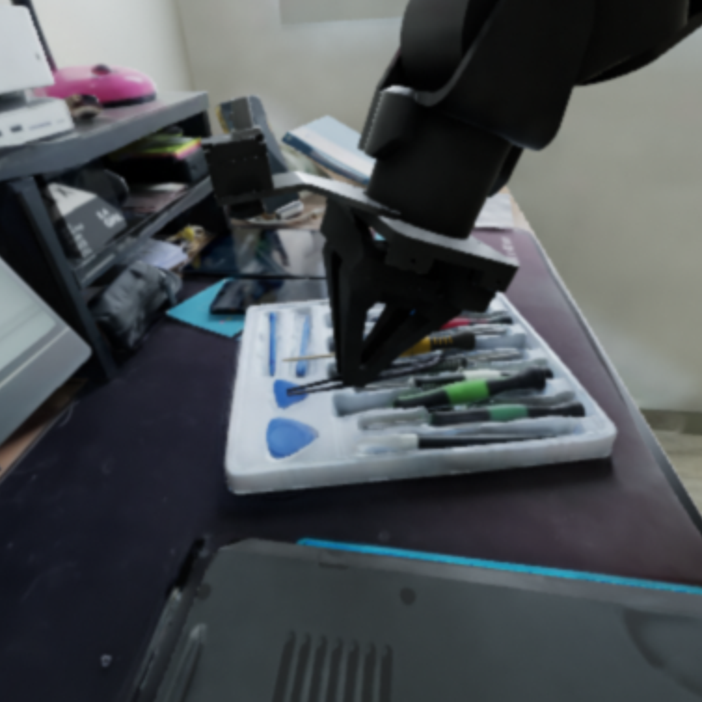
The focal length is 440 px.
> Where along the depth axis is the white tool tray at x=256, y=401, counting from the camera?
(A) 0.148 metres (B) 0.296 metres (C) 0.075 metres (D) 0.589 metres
(B) 0.296 metres
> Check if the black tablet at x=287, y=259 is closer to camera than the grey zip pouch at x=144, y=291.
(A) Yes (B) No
(B) No
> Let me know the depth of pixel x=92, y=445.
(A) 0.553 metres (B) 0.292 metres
(B) 0.292 metres
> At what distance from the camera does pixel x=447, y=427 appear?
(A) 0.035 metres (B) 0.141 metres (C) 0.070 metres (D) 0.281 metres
(D) 0.281 metres
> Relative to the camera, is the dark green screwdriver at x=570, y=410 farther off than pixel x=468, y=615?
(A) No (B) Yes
(B) Yes
